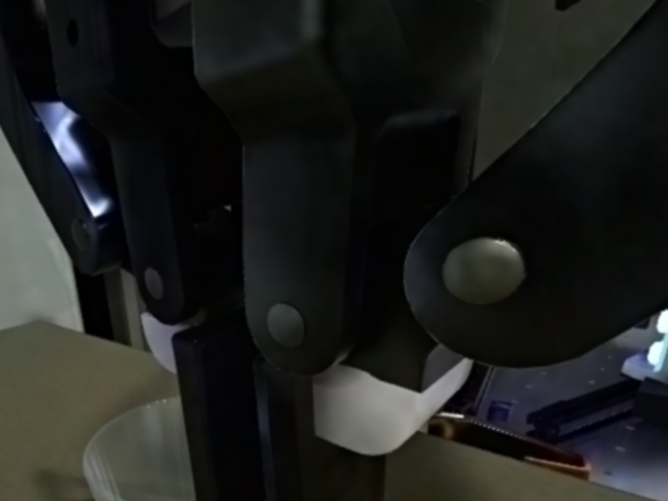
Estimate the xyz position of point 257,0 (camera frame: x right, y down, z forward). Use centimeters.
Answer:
(-0.7, -1.7, 3.7)

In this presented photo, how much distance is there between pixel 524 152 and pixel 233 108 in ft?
0.074

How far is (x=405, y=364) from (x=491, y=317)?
1.4 centimetres

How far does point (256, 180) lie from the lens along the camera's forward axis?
0.047m

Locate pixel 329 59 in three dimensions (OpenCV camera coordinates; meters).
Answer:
(-0.002, -0.013, 0.038)

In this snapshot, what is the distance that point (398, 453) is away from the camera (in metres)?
0.287

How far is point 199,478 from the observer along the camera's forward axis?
0.219 ft

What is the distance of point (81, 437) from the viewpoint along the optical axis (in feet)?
0.898

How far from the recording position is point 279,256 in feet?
0.156

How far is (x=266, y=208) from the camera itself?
4.7cm

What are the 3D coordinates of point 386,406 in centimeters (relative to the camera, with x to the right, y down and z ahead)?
(0.5, 1.7, 5.1)

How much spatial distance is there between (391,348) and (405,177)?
22 millimetres

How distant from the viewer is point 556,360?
3.6 cm

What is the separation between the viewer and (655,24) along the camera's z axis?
0.107 ft

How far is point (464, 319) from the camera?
0.126 ft
